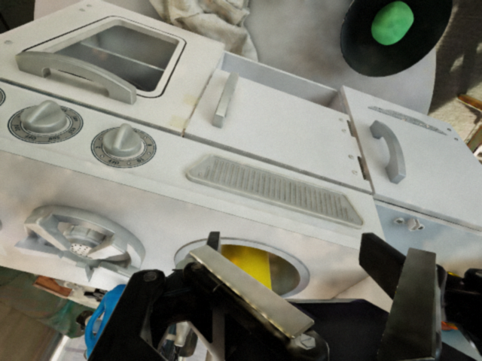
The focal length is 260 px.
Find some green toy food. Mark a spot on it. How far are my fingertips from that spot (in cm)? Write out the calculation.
Where the fingertips would meet: pixel (287, 237), depth ≈ 16.9 cm
Green toy food: pixel (392, 28), depth ≈ 44.1 cm
Forward = object depth - fingertip depth = 44.1 - 16.9 = 27.2 cm
Right of the fingertips ≈ 22.9 cm
Down from the fingertips ≈ -29.9 cm
Straight-line distance = sqrt(forward^2 + right^2 + down^2) = sqrt(27.2^2 + 22.9^2 + (-29.9)^2) = 46.5 cm
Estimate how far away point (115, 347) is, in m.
0.071
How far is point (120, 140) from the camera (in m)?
0.239
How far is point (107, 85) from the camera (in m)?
0.281
